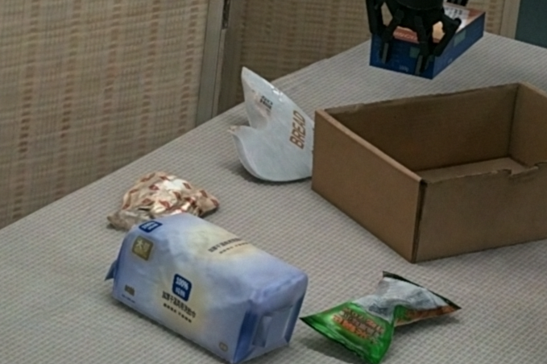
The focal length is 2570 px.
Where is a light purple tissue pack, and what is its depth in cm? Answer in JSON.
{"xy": [173, 275], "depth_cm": 303.1}
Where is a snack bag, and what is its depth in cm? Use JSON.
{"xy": [400, 301], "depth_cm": 308.9}
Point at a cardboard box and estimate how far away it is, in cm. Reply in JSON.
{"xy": [428, 166], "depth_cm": 357.1}
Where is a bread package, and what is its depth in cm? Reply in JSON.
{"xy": [261, 152], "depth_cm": 349.1}
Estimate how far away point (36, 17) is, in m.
3.65
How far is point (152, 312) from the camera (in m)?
3.05
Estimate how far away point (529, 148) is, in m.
3.61
